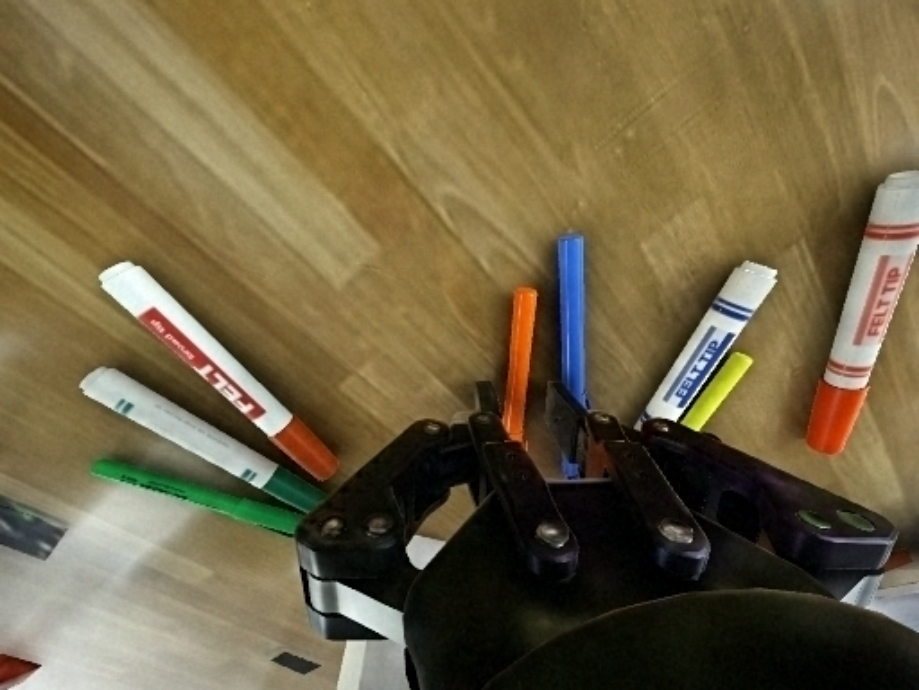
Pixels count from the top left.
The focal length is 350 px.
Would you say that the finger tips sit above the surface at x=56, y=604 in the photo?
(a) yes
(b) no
a

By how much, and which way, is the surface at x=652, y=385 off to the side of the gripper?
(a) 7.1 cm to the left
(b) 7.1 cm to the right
b

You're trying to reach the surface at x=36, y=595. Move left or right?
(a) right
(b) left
b

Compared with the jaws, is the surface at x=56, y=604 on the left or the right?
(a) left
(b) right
a

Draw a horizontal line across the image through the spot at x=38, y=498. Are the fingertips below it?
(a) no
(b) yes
a

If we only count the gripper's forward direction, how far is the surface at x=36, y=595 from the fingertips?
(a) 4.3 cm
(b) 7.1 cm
a

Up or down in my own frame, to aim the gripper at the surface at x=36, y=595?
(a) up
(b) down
b

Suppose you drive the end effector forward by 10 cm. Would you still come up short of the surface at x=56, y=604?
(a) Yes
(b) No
b

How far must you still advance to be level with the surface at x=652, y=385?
0.7 cm

